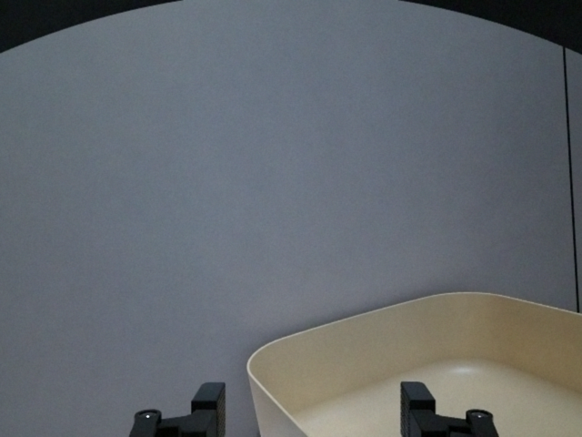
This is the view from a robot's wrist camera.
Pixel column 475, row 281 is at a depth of 51.4 cm.
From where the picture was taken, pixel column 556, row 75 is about 54.9 cm away.
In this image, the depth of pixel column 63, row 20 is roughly 1.6 cm.
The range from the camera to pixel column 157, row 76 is 37.1 cm.
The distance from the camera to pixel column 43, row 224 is 34.5 cm.
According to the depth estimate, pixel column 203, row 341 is 39.6 cm from the camera.
